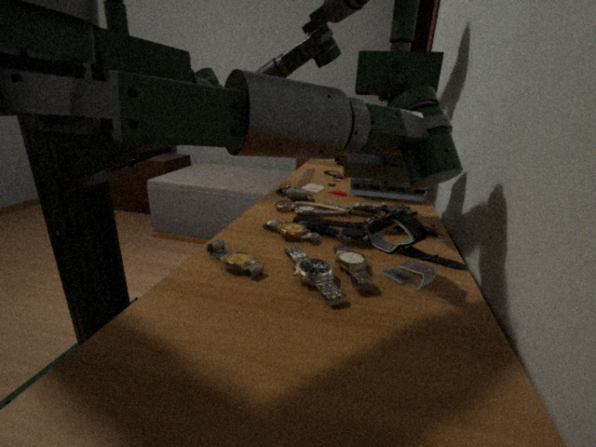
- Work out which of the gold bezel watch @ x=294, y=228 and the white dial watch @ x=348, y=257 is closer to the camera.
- the white dial watch
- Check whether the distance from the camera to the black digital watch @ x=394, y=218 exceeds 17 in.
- no
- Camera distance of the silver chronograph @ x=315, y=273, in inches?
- 13.5 in
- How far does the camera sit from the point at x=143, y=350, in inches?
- 9.8 in
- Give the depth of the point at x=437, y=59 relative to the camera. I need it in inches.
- 22.6 in
